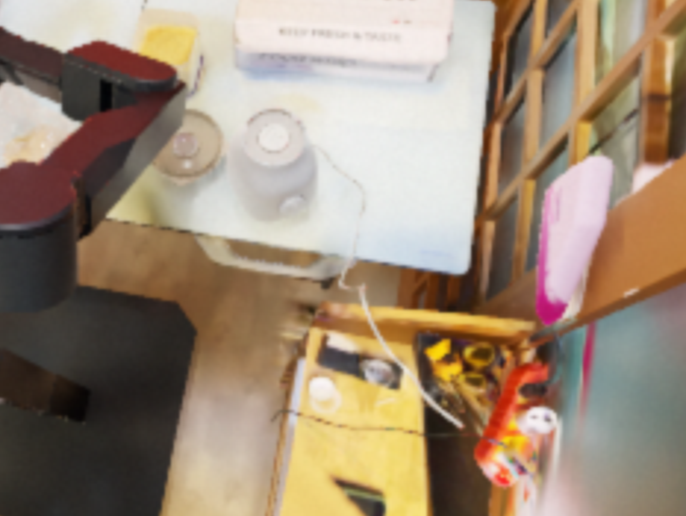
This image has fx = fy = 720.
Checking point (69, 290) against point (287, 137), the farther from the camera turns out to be point (287, 137).
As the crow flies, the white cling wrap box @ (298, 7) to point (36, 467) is 1.20 m.
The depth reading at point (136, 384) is 1.71 m.
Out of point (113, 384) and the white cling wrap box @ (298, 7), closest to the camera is the white cling wrap box @ (298, 7).
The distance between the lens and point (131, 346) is 1.73 m.
